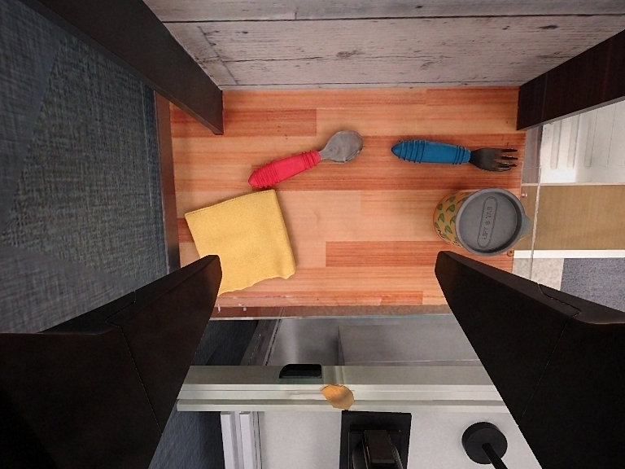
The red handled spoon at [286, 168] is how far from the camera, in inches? 12.0 inches
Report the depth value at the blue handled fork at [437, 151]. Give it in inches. 11.5 inches
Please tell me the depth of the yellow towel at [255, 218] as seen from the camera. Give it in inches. 12.2 inches
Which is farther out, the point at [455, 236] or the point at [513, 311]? the point at [455, 236]
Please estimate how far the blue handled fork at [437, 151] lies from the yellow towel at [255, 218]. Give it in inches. 8.3 inches
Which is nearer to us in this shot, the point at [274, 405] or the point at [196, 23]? the point at [196, 23]
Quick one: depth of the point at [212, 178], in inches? 12.5 inches
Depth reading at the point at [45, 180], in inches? 7.7 inches
